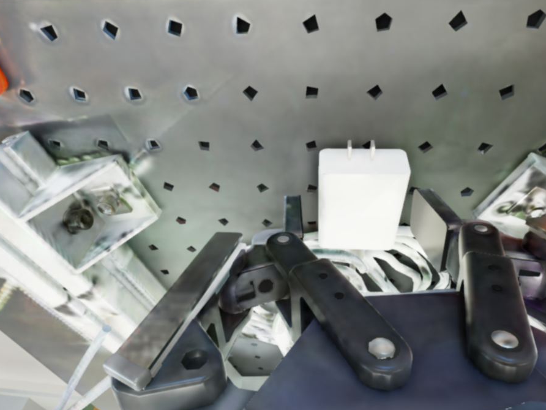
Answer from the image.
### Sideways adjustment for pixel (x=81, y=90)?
12.1 cm left

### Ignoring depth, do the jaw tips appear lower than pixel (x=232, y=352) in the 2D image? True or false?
false

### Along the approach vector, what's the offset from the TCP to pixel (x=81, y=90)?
around 1.1 cm

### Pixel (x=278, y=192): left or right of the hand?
left

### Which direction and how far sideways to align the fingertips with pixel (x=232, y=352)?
8.2 cm left

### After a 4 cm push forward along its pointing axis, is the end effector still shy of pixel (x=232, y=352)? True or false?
true

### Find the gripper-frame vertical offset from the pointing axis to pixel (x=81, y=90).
5.0 cm up

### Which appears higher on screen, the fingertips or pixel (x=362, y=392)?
the fingertips

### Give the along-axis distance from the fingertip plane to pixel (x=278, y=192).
around 1.9 cm

